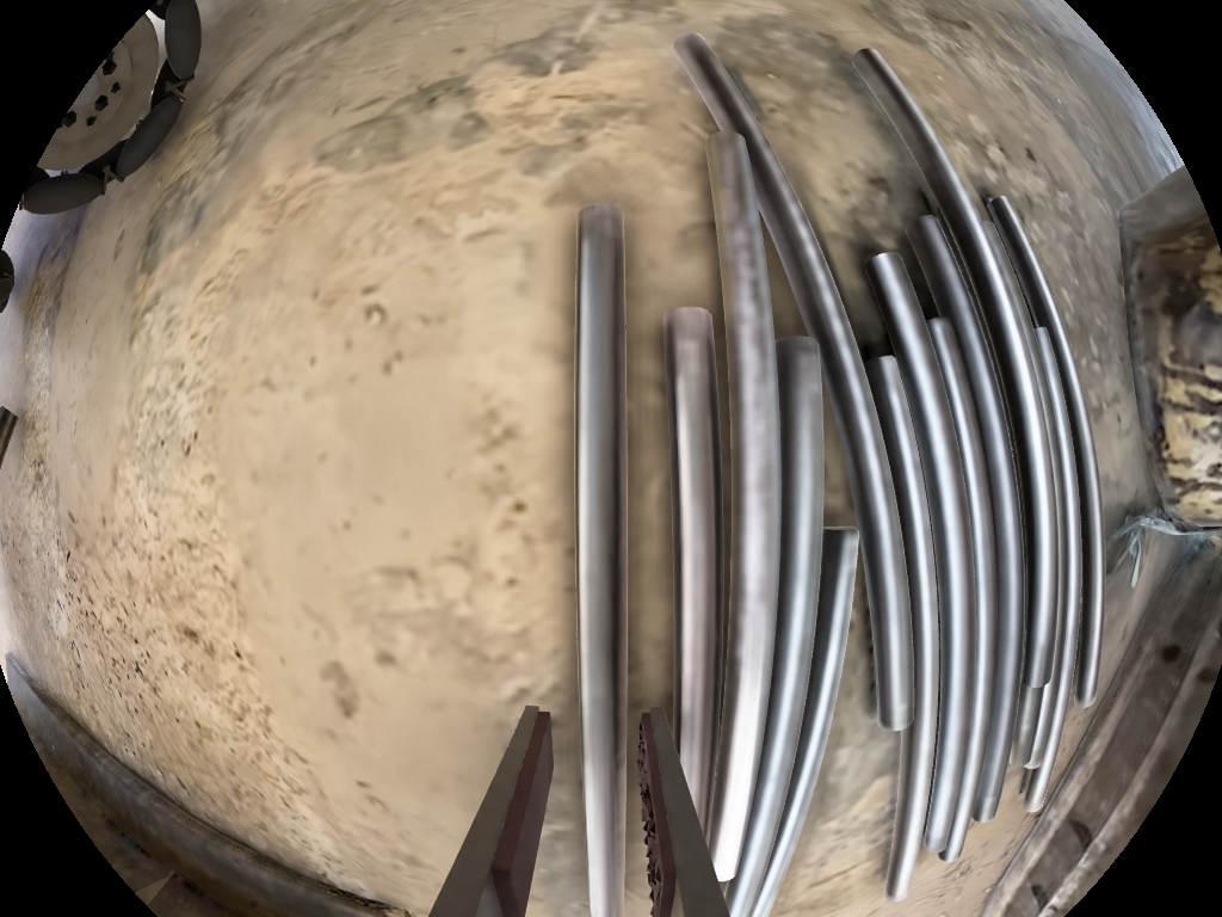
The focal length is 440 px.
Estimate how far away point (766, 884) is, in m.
0.098
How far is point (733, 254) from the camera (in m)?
0.101
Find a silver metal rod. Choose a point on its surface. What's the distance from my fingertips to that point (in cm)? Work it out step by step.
Where the fingertips would meet: at (594, 741), depth ~ 9.9 cm
Silver metal rod: at (606, 752), depth ~ 9.7 cm
Ahead = object depth - fingertip depth = 9.7 - 9.9 = -0.2 cm
Right of the fingertips ~ 0.3 cm
Down from the fingertips ~ 0.2 cm
Distance = sqrt(ahead**2 + right**2 + down**2) = sqrt((-0.2)**2 + 0.3**2 + 0.2**2) = 0.4 cm
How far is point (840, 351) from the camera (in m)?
0.101
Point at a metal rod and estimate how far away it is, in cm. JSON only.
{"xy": [887, 530], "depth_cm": 9.9}
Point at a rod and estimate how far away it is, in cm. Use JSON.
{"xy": [801, 383], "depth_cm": 9.8}
